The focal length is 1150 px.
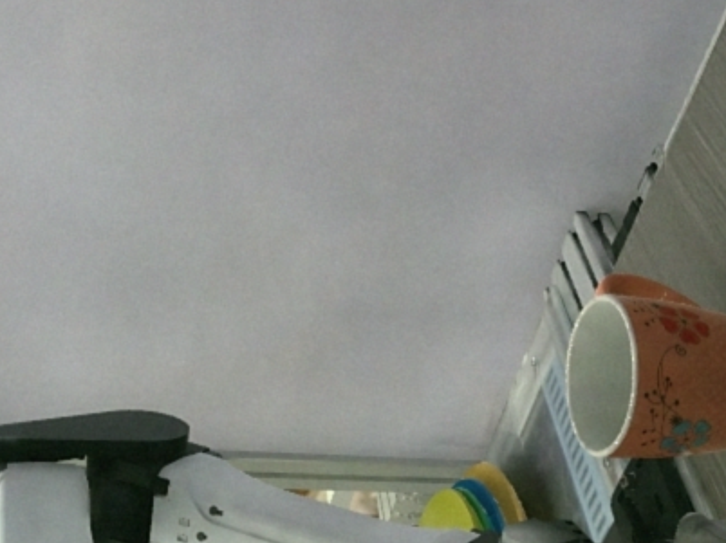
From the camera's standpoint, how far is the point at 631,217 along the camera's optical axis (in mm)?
820

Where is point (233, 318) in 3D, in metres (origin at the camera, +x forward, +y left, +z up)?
(0.911, 0.102, -0.037)

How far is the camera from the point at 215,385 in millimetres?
958

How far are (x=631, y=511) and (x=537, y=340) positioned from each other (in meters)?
0.246

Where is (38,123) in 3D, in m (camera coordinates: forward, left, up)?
(0.774, 0.219, 0.100)

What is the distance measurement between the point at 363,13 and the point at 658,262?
25.1cm

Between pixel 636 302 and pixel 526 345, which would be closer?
pixel 636 302

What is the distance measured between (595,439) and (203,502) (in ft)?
0.783

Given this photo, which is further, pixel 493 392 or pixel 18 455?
pixel 493 392

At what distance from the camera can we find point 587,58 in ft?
2.602

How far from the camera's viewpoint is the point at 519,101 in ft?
2.656

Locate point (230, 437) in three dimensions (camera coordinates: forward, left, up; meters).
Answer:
(1.002, 0.116, -0.145)

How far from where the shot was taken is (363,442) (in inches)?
40.47

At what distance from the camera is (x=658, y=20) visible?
2.559 ft

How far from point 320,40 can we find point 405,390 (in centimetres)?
35.1

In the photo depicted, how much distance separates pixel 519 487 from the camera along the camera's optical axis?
3.097 ft

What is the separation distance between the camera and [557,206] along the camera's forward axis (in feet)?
2.875

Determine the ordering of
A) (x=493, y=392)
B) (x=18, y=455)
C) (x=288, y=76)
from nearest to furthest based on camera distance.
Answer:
(x=18, y=455)
(x=288, y=76)
(x=493, y=392)

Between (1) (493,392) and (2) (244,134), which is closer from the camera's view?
(2) (244,134)

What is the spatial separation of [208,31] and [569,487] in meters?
0.417

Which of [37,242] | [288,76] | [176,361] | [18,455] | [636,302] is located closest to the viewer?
[636,302]

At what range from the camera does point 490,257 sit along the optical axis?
90.2 centimetres

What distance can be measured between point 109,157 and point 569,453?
39.6 centimetres
